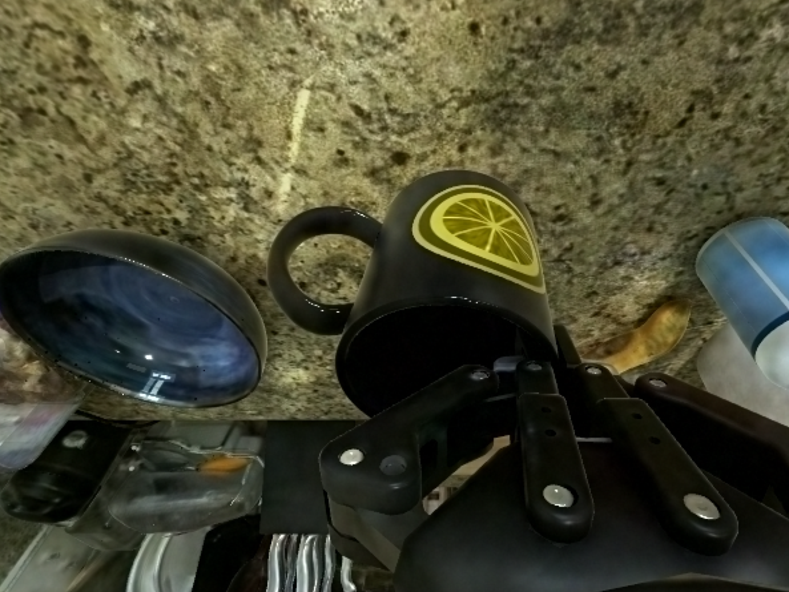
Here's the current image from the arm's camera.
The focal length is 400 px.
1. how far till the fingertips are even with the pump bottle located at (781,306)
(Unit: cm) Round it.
9 cm
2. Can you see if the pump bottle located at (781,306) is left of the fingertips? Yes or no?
no
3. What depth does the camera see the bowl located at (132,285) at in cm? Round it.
36 cm
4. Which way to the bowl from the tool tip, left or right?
left
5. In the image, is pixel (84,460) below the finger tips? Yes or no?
yes
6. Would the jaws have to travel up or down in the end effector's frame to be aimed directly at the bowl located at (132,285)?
down
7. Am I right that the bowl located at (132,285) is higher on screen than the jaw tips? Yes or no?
yes
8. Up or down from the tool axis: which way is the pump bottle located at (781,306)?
down
